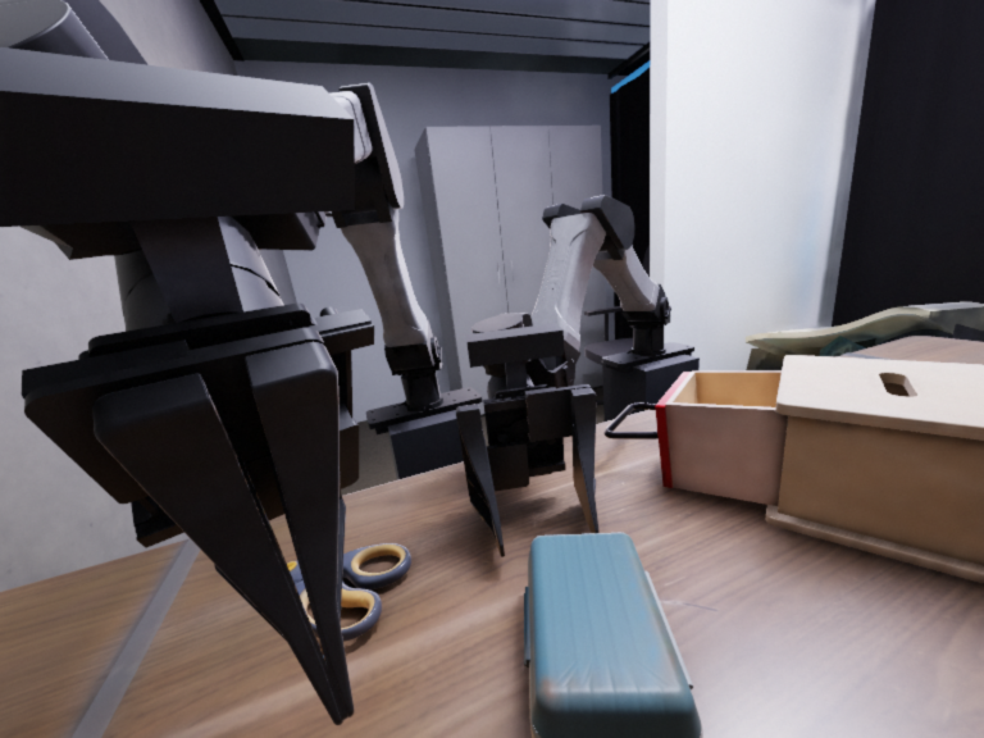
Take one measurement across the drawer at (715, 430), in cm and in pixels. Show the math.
Physical size ≈ 17.2 cm
Edges: (615, 419), (785, 439)
Size in the image = √((785 − 615)² + (439 − 419)²) = 171 px
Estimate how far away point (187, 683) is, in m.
0.250
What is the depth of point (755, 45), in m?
1.396
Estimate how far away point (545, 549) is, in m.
0.264
